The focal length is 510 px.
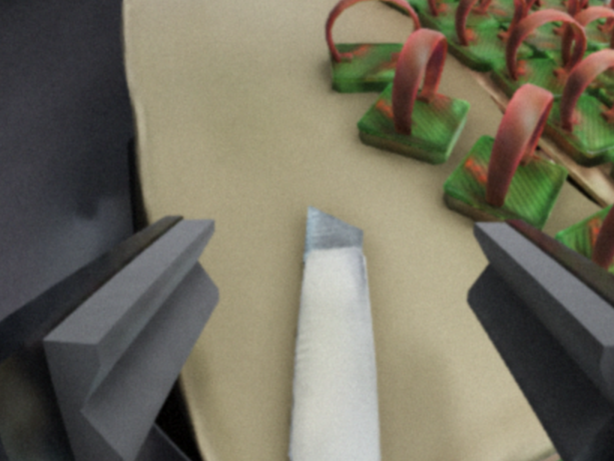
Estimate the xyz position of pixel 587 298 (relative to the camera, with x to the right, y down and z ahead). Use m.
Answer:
(0.040, 0.009, 0.064)

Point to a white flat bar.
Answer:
(332, 415)

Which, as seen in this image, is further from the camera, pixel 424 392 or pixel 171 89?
pixel 171 89

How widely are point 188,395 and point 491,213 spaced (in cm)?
12.5

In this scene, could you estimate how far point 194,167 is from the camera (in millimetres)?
217

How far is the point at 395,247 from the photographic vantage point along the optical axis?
18.0 centimetres

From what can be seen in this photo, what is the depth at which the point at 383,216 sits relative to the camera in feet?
0.626

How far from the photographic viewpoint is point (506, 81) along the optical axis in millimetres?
249

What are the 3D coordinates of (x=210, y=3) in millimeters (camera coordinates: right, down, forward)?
(-76, -175, 361)

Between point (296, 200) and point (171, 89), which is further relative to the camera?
point (171, 89)

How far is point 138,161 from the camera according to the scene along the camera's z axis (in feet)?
0.731

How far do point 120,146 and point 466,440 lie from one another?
1784mm

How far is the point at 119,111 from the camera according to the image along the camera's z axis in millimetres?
1892

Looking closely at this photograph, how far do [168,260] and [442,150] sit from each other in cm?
15.0

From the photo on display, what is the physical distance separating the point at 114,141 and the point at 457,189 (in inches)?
69.41

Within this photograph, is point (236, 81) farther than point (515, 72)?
Yes

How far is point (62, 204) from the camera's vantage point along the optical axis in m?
1.523

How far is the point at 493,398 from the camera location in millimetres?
136
